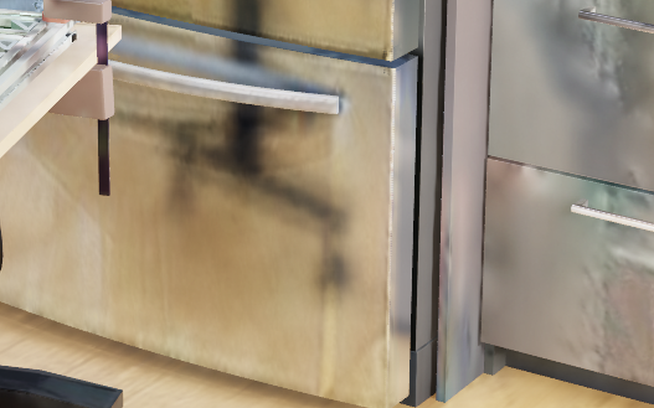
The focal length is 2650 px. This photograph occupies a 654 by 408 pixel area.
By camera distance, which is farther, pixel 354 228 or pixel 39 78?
pixel 354 228

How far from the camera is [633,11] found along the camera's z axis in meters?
3.895

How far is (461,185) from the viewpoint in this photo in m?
4.064

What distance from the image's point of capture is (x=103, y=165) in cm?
360.6

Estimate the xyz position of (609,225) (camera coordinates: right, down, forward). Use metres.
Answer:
(0.430, 0.032, 4.030)

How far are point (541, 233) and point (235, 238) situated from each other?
1.554 ft

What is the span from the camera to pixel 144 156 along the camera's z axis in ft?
13.587

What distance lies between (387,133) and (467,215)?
26.3 centimetres

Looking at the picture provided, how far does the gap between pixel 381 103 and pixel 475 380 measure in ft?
1.909

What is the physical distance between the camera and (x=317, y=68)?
392.4cm

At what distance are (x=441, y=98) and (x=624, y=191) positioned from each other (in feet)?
1.018

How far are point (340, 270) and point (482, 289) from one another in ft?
0.948

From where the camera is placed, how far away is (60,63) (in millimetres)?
3492

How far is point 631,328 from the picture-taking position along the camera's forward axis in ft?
13.353

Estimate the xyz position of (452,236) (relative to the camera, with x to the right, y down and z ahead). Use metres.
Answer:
(0.192, 0.050, 4.075)

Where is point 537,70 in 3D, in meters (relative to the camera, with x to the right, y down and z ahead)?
(0.319, -0.203, 4.013)

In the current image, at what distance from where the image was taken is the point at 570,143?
13.204ft

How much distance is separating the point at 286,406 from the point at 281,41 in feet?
1.943

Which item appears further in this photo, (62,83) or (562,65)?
(562,65)

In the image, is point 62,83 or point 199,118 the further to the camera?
point 199,118

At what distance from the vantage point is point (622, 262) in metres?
4.040
